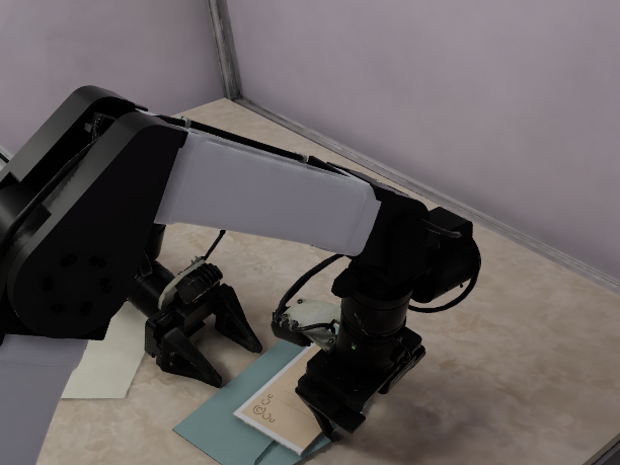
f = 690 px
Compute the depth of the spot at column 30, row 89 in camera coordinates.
Roughly 53 inches.
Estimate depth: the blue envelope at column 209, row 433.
Roughly 28 inches.
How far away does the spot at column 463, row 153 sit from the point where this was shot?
Roughly 40 inches.
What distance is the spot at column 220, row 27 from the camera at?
Roughly 59 inches.
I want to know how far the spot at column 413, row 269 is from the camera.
Roughly 21 inches.
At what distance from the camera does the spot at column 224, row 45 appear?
Roughly 60 inches.
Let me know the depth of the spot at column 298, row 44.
Roughly 51 inches.
